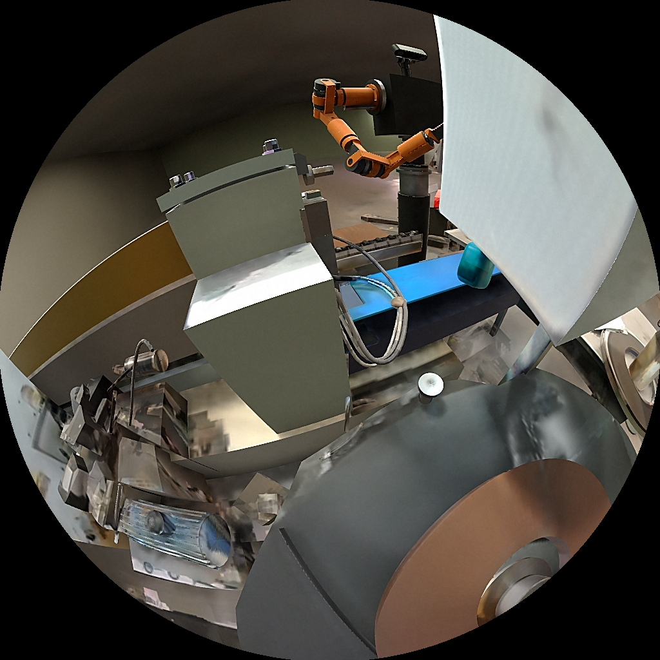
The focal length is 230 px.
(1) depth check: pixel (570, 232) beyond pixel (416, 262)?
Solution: no
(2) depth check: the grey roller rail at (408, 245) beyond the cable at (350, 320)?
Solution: yes
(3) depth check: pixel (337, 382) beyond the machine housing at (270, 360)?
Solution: yes
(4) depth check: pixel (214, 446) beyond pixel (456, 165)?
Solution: yes
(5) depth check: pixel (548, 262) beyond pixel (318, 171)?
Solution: no
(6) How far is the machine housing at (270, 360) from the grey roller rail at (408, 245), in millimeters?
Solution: ~701 mm
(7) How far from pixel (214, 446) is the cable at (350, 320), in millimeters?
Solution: ~377 mm
